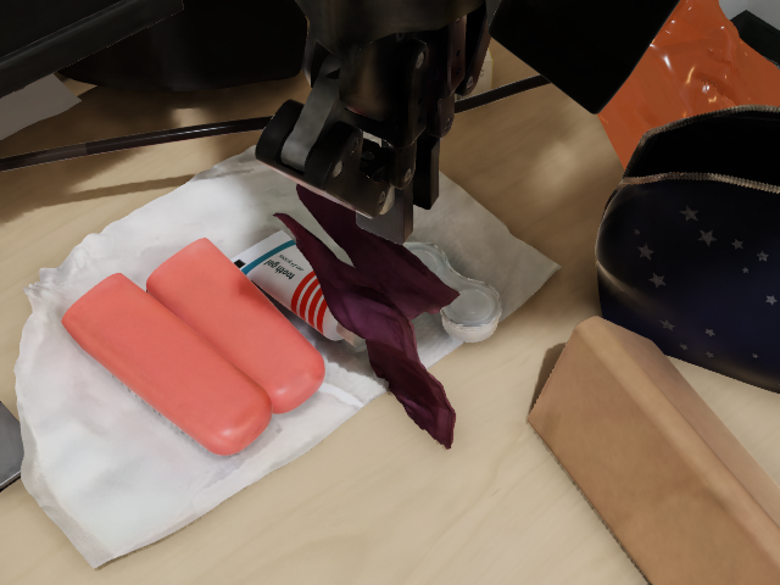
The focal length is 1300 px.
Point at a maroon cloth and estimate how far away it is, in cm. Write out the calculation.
Location: (363, 305)
Edge pixels: (352, 332), (431, 270)
Apparent size = √((431 - 352)² + (332 - 270)²) = 100 px
Real size ≈ 4.2 cm
Distance = focal length × real size / apparent size = 1300 × 4.2 / 100 = 54.6 cm
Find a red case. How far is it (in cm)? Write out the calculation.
Location: (217, 393)
Edge pixels: (142, 398), (197, 332)
Apparent size = √((197 - 142)² + (398 - 332)²) = 86 px
Real size ≈ 4.1 cm
Distance = focal length × real size / apparent size = 1300 × 4.1 / 86 = 62.0 cm
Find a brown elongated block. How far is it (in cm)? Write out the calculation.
Location: (607, 393)
Edge pixels: (603, 520), (720, 418)
Apparent size = √((720 - 603)² + (520 - 418)²) = 155 px
Real size ≈ 7.0 cm
Distance = focal length × real size / apparent size = 1300 × 7.0 / 155 = 58.7 cm
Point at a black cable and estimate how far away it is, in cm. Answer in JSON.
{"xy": [95, 148], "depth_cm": 62.0}
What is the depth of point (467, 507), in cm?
58.5
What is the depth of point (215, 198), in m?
0.701
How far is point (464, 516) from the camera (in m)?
0.583
